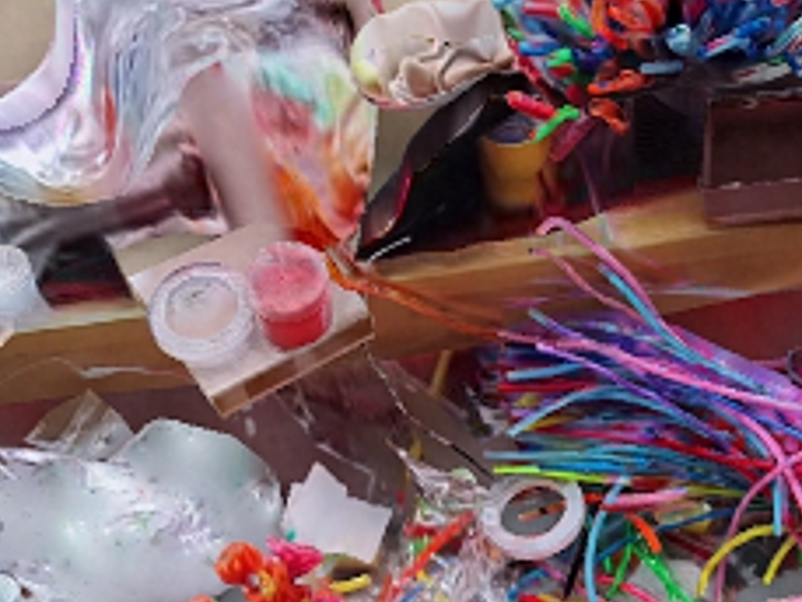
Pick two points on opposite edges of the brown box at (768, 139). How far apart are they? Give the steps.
Physical size ≈ 9.0 cm
Edges: (764, 91), (775, 209)
Apparent size = √((775 − 764)² + (209 − 91)²) = 119 px
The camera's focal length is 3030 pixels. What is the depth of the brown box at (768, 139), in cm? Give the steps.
Depth = focal length × physical size ÷ apparent size = 3030 × 9.0 ÷ 119 = 229.2 cm
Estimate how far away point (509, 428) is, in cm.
227.1
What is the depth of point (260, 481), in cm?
228.8
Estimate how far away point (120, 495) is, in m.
2.268
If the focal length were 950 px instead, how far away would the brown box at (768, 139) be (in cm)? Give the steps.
Depth = focal length × physical size ÷ apparent size = 950 × 9.0 ÷ 119 = 71.8 cm
